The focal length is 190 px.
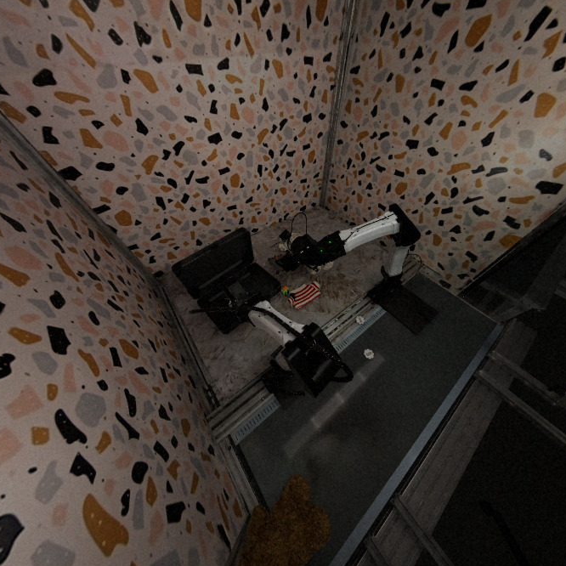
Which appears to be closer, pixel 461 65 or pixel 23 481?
pixel 23 481

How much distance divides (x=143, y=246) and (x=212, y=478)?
0.909 meters

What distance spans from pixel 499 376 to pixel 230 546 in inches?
39.45

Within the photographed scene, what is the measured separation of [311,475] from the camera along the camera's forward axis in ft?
1.827

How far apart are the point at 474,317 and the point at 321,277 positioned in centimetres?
72.1

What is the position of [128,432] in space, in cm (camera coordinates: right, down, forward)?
(-26.7, 26.3, 35.3)

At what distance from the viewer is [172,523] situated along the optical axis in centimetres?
31.4

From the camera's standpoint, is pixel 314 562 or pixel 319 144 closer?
pixel 314 562

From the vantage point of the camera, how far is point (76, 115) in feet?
1.910

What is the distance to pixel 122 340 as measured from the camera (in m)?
0.512

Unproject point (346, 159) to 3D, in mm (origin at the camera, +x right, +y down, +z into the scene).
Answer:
(396, -746, 1134)

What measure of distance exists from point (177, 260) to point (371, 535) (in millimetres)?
1254

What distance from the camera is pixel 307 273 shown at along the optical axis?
3.350 feet

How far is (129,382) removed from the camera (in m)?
0.438

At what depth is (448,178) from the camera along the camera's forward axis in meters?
0.794

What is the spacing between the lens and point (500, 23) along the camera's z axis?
541 mm

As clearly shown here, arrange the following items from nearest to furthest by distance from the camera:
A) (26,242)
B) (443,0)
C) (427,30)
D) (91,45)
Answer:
(26,242)
(91,45)
(443,0)
(427,30)

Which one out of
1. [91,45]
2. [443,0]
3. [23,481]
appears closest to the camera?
[23,481]

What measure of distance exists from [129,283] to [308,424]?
0.832 meters

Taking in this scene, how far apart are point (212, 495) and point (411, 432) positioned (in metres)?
0.605

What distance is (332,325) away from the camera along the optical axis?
838 millimetres

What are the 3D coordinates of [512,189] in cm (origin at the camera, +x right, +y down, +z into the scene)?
(84.9, -34.4, 65.0)

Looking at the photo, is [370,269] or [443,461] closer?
[443,461]
